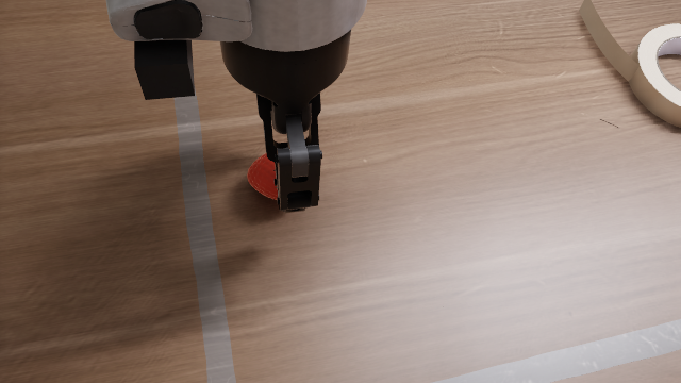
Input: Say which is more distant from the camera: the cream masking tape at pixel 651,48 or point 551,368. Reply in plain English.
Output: Farther: the cream masking tape at pixel 651,48
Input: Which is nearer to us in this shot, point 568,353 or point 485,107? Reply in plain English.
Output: Closer: point 568,353
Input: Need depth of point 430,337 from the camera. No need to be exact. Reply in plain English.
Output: 0.45 m, roughly.
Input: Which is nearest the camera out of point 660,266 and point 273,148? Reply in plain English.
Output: The closer one is point 273,148.
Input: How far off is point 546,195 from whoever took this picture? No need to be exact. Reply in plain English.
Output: 0.52 m.
